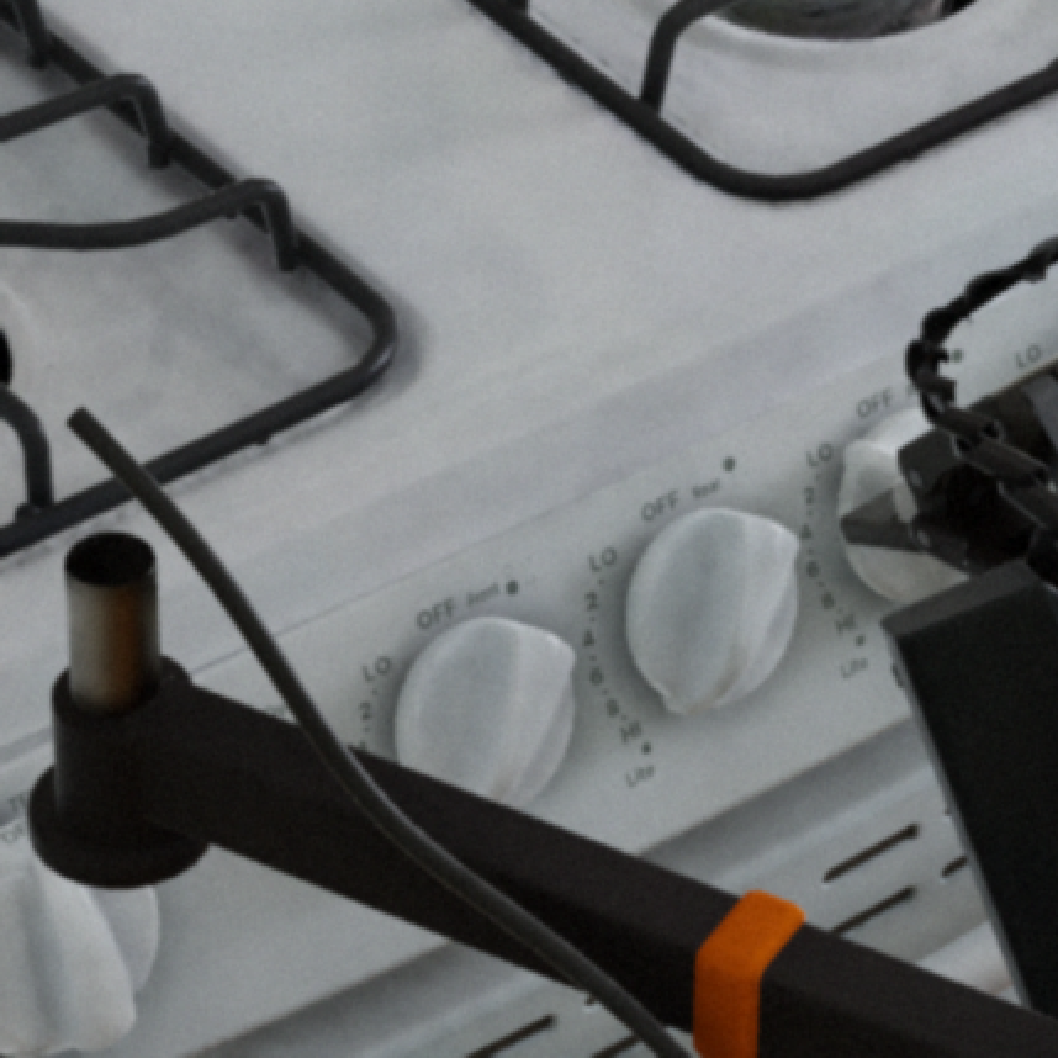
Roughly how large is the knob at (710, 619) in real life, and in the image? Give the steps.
Actual span ~ 5.1 cm
Edges: (707, 709), (715, 508)
Apparent span = sqrt((715 - 707)**2 + (709 - 508)**2) = 201 px
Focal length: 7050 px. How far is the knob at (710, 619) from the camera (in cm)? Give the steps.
Distance = focal length * actual span / apparent span = 7050 * 5.1 / 201 = 178.9 cm
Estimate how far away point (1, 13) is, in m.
1.890
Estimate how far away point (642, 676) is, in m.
1.799
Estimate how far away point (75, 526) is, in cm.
175.6
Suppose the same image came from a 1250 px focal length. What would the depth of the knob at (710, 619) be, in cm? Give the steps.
Distance = focal length * actual span / apparent span = 1250 * 5.1 / 201 = 31.7 cm
